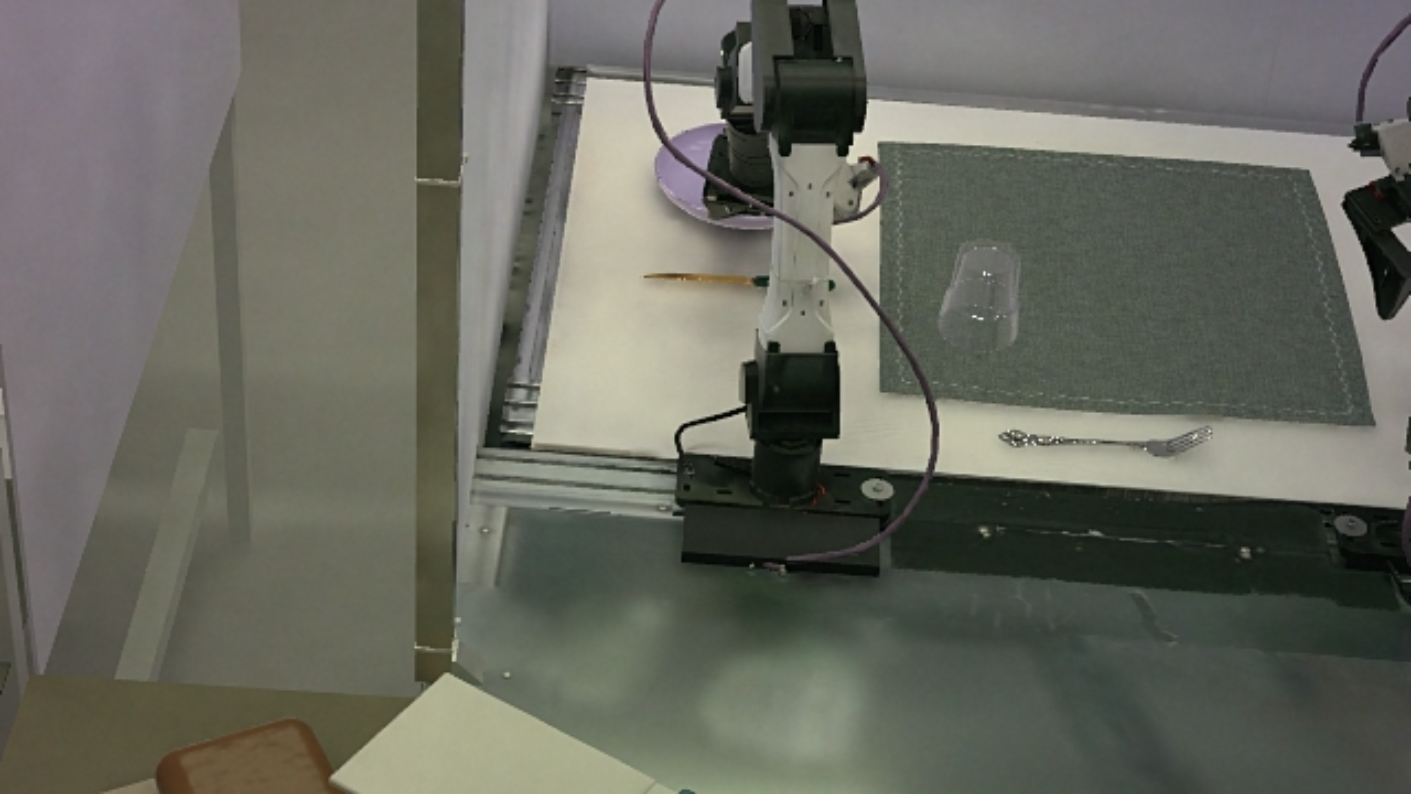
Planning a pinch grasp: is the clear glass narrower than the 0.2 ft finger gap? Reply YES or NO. NO
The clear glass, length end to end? 0.4 ft
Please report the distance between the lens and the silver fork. 8.2 ft
